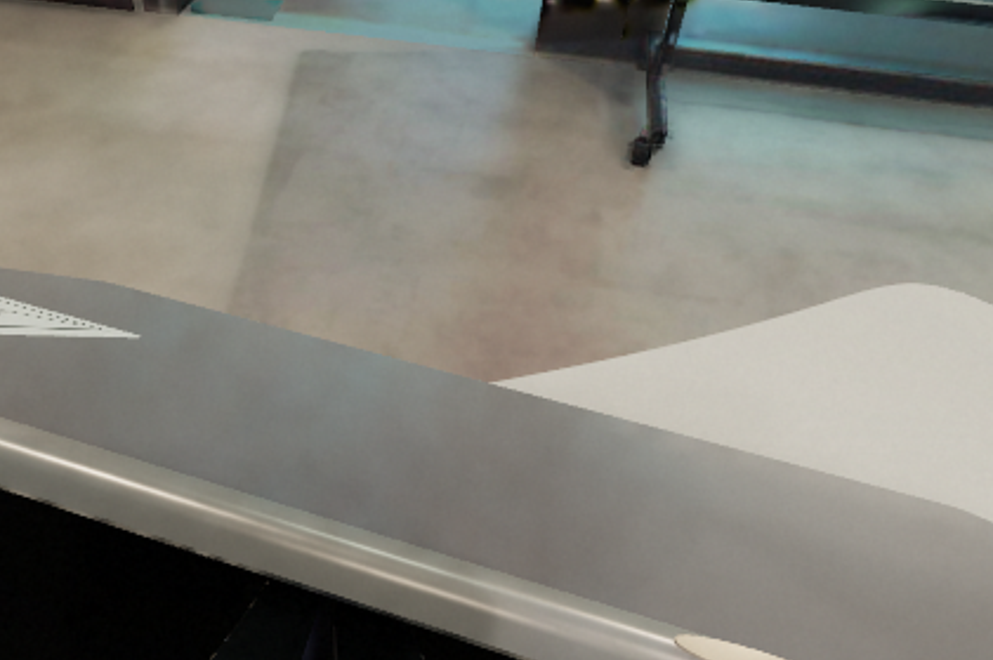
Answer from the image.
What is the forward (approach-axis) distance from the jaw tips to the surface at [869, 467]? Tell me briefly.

About 16.2 centimeters, forward only.

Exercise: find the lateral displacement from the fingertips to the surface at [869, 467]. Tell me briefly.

About 17.8 centimeters to the right, I think.

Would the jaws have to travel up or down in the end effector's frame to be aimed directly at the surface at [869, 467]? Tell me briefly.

It's down.

